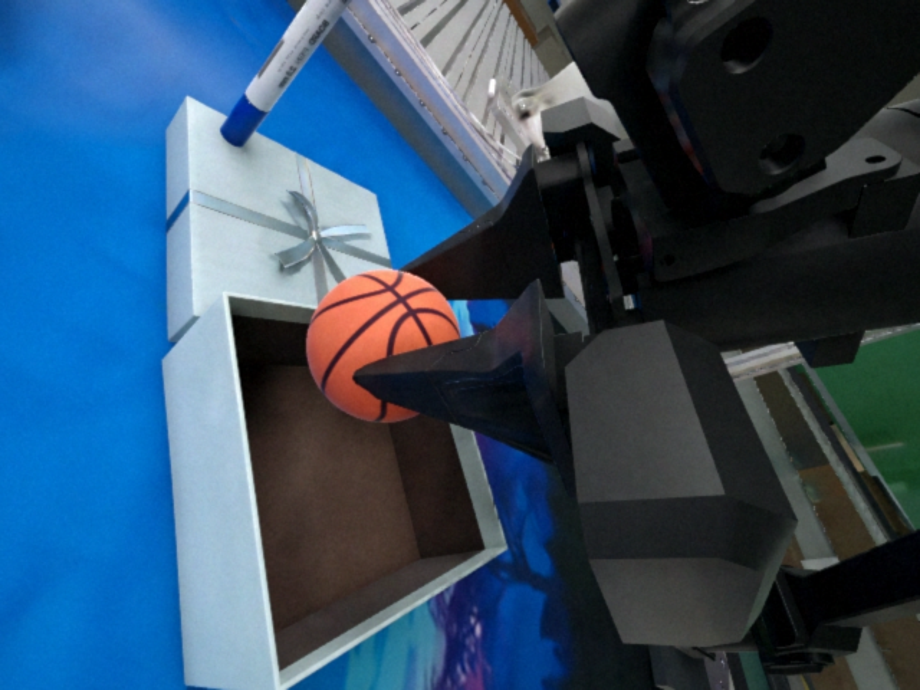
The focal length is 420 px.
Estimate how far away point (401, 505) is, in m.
0.288
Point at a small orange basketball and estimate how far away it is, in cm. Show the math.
Pixel: (345, 322)
Opposite edges: (341, 409), (414, 276)
Size in the image = √((414 - 341)² + (409 - 276)²) = 152 px
Physical size ≈ 5.6 cm
Depth = focal length · physical size / size in the image = 420 · 5.6 / 152 = 15.5 cm
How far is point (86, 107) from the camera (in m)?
0.233
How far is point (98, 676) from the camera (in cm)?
15.2
